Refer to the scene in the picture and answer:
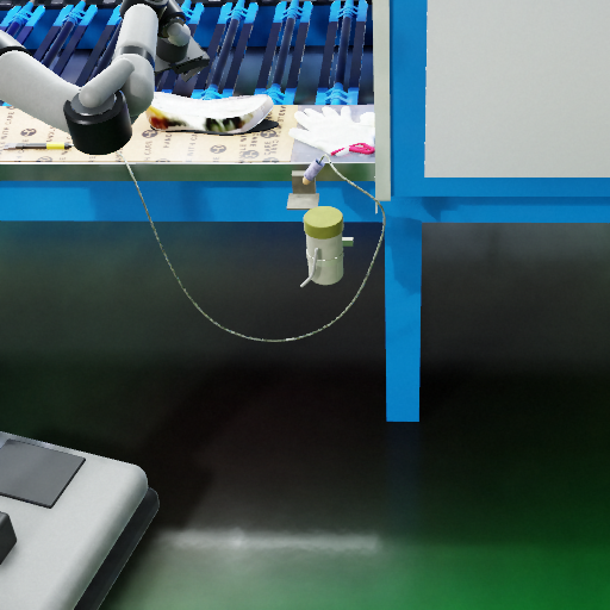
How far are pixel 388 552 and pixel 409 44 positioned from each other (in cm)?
111.1

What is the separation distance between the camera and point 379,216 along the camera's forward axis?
2347 millimetres

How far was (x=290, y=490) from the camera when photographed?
2564mm

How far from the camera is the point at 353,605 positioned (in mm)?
2302

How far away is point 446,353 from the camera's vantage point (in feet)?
9.56

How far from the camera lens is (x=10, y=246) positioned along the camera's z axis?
341.9 cm

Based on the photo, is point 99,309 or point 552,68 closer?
point 552,68

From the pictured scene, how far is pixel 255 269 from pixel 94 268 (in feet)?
1.60

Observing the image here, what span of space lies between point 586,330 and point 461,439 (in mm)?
542

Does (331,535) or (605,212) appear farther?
(331,535)

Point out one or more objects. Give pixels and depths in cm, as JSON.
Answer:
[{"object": "brown cardboard strip", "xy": [271, 143], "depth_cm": 220.1}, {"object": "white work glove", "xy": [332, 135], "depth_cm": 219.9}, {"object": "shoe sole", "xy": [175, 117], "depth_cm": 223.6}, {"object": "cylindrical container", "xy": [318, 226], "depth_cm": 205.4}]

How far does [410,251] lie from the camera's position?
239.9 centimetres

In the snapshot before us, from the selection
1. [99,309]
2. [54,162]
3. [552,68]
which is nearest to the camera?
[552,68]

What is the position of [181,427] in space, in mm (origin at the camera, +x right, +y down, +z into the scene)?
(-309, 306, 2748)

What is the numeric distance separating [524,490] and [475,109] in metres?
0.98

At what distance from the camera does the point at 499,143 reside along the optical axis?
6.595 ft

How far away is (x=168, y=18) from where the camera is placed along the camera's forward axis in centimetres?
177.0

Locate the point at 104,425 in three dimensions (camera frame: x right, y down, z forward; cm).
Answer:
(-50.6, 30.5, 276.7)
